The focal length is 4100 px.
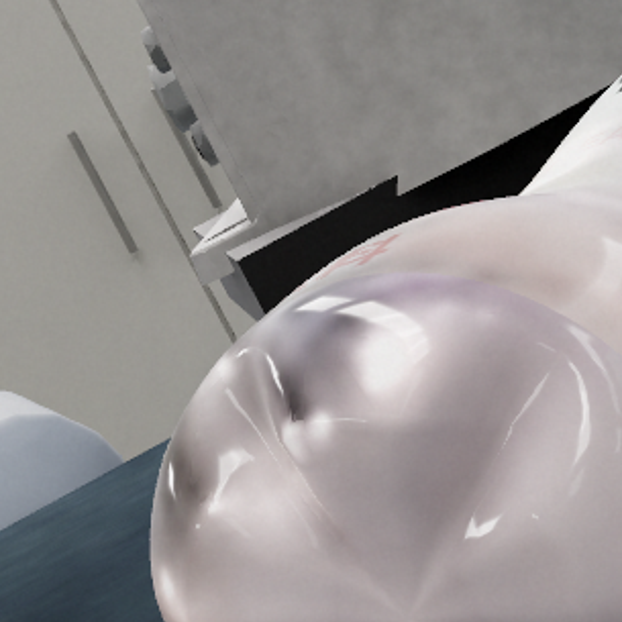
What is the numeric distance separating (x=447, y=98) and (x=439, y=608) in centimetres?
67.7

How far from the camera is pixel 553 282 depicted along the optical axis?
408 mm

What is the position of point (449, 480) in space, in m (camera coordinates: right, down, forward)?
(0.014, 0.017, 0.403)

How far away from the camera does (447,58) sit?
1.079 m

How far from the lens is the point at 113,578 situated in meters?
0.804

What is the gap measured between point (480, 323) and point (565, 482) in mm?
18

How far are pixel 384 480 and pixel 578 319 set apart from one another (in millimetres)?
25

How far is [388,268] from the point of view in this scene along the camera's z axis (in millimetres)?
412

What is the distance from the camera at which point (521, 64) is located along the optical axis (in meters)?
1.078

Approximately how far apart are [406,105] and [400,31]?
19 mm

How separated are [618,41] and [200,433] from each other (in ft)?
2.229

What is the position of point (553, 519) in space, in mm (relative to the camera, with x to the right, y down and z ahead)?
(23, 20, 394)

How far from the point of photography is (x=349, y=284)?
41.1 cm

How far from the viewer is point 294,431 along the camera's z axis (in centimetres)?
40.3

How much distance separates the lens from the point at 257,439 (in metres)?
0.416

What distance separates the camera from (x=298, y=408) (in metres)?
0.404

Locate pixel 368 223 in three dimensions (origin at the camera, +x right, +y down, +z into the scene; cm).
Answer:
(1.5, -2.3, 108.4)
